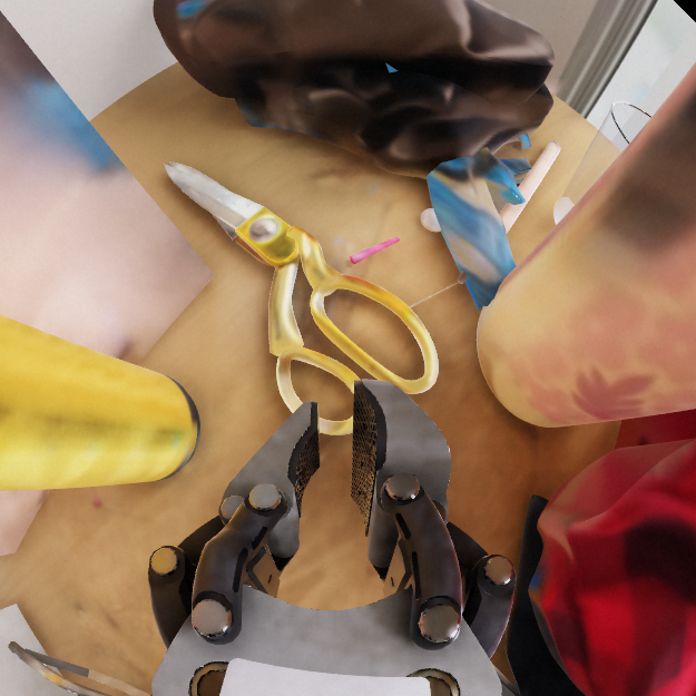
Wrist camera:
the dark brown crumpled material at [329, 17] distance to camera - 5.0 inches
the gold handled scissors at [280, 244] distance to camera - 6.2 inches
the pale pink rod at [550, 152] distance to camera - 7.3 inches
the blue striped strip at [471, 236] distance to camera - 5.9 inches
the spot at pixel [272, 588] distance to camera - 3.1 inches
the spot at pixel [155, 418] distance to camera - 4.1 inches
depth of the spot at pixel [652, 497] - 2.6 inches
